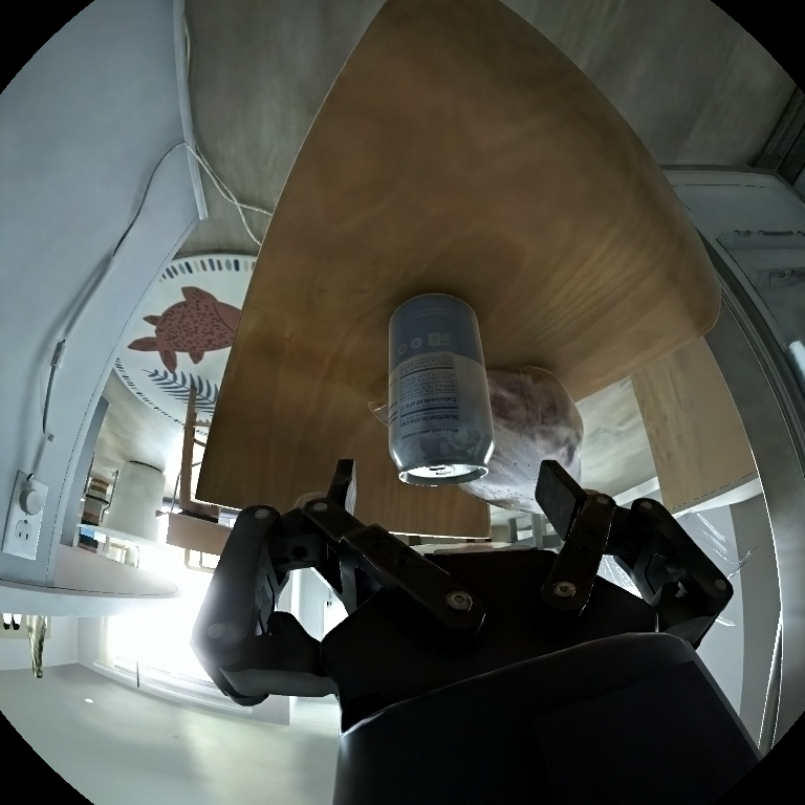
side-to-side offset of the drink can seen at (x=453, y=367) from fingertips 1.0 cm to the right
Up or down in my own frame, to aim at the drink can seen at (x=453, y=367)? Up
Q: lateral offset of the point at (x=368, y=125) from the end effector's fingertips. 3.7 cm to the left
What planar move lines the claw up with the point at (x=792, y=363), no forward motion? 44.1 cm to the right, 6.0 cm up
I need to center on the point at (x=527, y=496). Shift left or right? Right
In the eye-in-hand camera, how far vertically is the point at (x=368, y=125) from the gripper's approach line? 16.6 cm up
